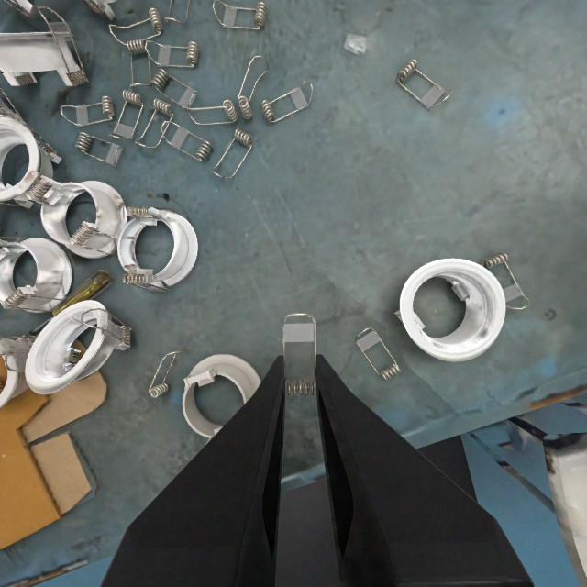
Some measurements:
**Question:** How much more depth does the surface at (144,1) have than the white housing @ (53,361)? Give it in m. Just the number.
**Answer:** 0.025

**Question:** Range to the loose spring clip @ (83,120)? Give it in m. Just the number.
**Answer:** 0.187

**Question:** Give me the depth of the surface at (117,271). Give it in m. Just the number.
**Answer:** 0.186

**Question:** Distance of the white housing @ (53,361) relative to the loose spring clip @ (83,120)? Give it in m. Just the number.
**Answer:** 0.191

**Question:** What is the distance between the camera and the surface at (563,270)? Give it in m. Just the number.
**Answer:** 0.159

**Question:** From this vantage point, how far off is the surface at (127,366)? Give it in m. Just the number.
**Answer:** 0.184

